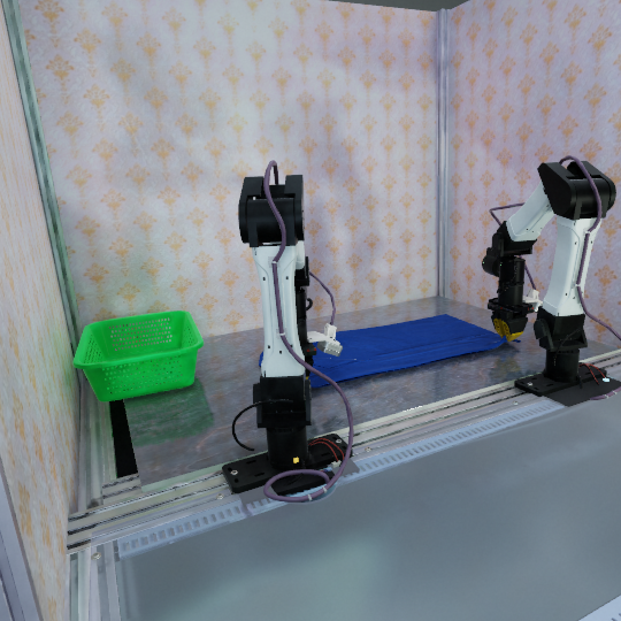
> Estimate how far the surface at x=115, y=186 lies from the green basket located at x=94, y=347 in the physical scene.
~1.4 ft
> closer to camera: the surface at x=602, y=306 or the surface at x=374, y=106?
the surface at x=602, y=306
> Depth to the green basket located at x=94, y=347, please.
~4.1 ft
